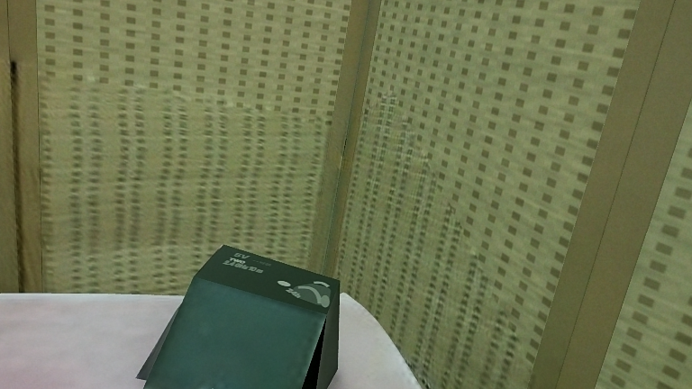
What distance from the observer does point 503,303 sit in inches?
24.81

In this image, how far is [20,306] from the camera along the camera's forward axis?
1.630ft

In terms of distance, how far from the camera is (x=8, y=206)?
770mm

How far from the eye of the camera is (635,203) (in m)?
0.492

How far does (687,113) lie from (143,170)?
69.5 cm

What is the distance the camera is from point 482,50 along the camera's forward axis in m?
0.655

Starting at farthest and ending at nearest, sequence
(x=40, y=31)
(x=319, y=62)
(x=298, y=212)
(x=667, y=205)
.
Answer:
(x=298, y=212) > (x=319, y=62) > (x=40, y=31) > (x=667, y=205)

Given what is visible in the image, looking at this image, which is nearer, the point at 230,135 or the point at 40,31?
the point at 40,31

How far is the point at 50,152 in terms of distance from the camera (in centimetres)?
76.9

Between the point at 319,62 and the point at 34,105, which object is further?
the point at 319,62

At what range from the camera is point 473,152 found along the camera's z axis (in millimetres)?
670

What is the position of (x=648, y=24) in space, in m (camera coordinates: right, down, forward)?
(0.260, -0.146, 0.475)

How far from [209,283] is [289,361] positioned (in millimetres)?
88

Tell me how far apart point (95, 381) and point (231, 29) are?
0.546 metres

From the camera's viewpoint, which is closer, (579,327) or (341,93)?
(579,327)

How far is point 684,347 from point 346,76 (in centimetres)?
61.7

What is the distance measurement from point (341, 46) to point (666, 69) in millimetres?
526

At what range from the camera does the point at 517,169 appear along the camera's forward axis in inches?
23.98

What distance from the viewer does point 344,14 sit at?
0.874m

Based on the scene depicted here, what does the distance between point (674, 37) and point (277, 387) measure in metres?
0.421

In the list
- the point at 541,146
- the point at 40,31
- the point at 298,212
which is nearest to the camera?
the point at 541,146

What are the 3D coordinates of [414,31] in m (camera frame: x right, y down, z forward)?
(0.096, -0.231, 0.779)

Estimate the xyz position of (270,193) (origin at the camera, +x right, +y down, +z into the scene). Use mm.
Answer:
(-127, -2, 930)
